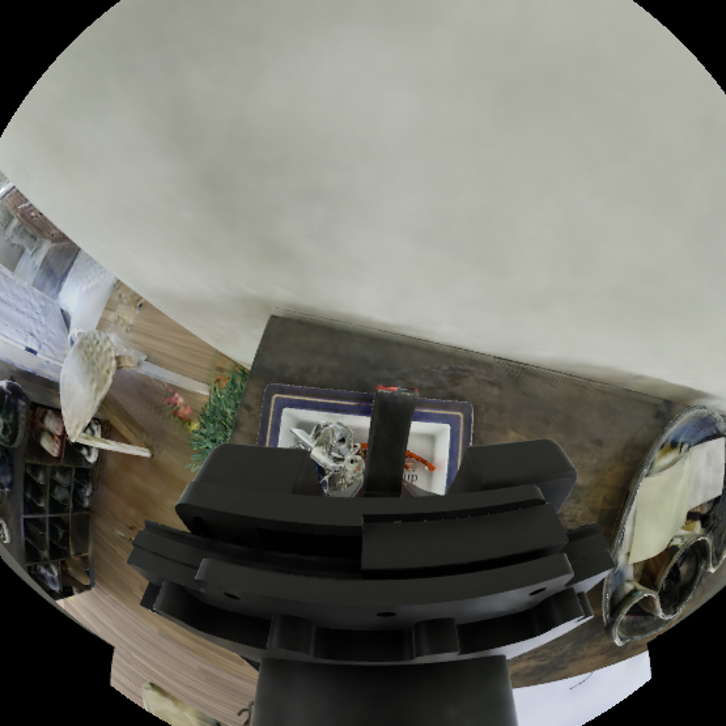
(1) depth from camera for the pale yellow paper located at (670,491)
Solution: ~16.4 cm.
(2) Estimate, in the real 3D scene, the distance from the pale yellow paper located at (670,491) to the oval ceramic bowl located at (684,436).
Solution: ~7.8 cm.
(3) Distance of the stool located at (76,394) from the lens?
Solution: ~57.3 cm.
